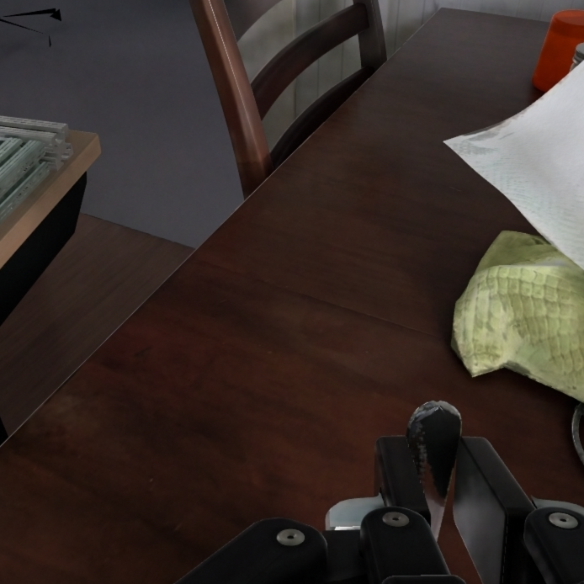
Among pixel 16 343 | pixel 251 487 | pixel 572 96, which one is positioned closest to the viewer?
pixel 251 487

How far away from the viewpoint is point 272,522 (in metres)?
0.12

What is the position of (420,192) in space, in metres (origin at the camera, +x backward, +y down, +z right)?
(-0.717, -0.102, 0.131)

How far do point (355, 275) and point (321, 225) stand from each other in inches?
3.23

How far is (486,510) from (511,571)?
0.01 meters

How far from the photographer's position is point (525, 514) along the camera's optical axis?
12.8cm

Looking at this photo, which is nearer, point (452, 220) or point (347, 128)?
point (452, 220)

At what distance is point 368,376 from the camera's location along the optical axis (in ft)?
1.72

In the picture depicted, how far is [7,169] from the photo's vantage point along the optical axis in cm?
65.9

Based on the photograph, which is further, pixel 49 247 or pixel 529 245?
pixel 49 247

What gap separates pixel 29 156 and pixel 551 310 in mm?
498

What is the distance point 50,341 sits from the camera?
5.394 feet

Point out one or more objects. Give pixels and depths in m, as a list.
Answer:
- wire utensil (582, 455): 0.461 m

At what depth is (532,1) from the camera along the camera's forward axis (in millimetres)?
1079

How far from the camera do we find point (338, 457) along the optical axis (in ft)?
1.53

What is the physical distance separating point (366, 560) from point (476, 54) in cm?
98.7

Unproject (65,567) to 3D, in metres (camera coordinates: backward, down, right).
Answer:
(-0.408, 0.161, -0.133)

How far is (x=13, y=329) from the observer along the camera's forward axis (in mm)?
1675
